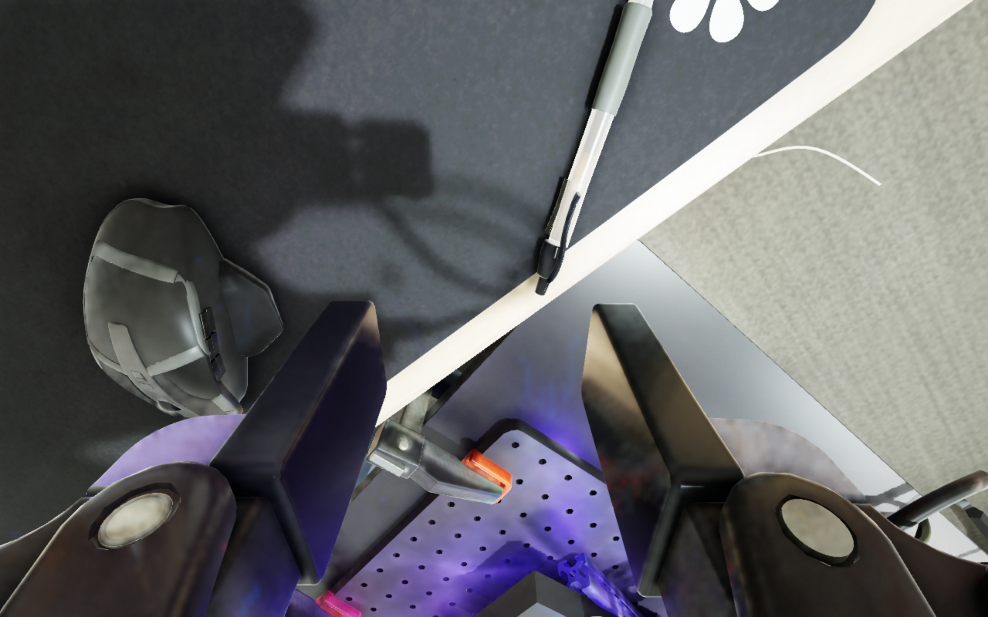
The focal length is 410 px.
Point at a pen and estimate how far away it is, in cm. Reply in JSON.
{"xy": [578, 181], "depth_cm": 18.5}
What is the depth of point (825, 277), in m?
1.018
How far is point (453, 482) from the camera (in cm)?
27.1
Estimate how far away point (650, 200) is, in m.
0.203
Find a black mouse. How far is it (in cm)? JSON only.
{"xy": [160, 271], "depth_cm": 18.0}
